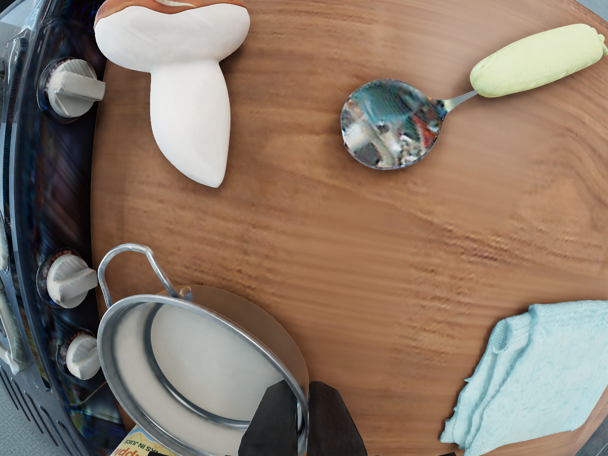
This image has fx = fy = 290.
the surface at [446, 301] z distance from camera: 4.2 inches
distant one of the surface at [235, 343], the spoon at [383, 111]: the surface at [235, 343]
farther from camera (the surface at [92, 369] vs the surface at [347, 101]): the surface at [92, 369]
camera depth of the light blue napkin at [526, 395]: 3.9 inches
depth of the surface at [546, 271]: 3.8 inches
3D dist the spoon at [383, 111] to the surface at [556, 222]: 3.6 inches
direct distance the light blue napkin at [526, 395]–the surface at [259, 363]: 5.5 inches
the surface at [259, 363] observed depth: 4.7 inches
